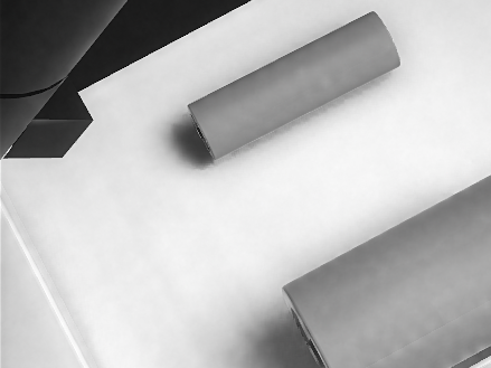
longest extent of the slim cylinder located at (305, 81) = 0.050 meters
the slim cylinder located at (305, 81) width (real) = 0.015 meters
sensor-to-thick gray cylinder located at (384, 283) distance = 0.371 meters
